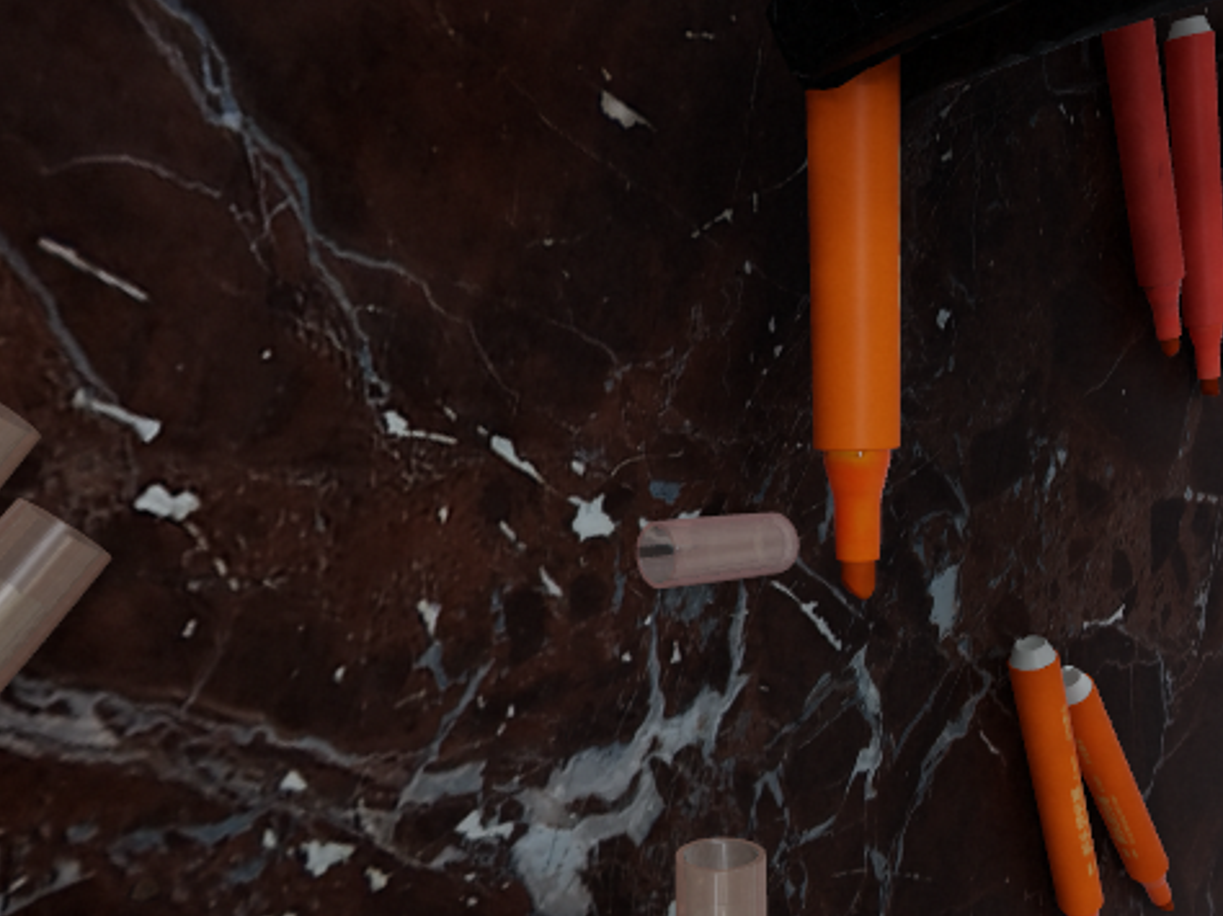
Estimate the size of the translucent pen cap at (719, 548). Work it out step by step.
Real size ≈ 3.8 cm
Opposite edges: (637, 556), (799, 542)
Size in the image = √((799 − 637)² + (556 − 542)²) = 163 px
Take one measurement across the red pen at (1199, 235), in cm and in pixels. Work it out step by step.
Real size ≈ 12.3 cm
Opposite edges: (1188, 18), (1208, 394)
Size in the image = √((1208 − 1188)² + (394 − 18)²) = 377 px
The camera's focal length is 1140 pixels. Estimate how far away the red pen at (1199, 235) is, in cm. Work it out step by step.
Depth = focal length × real size / size in the image = 1140 × 12.3 / 377 = 37.2 cm
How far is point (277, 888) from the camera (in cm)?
19.8
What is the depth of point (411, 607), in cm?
21.1
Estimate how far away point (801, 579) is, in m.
0.282
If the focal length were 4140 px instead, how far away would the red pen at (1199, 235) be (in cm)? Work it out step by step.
Depth = focal length × real size / size in the image = 4140 × 12.3 / 377 = 135.1 cm
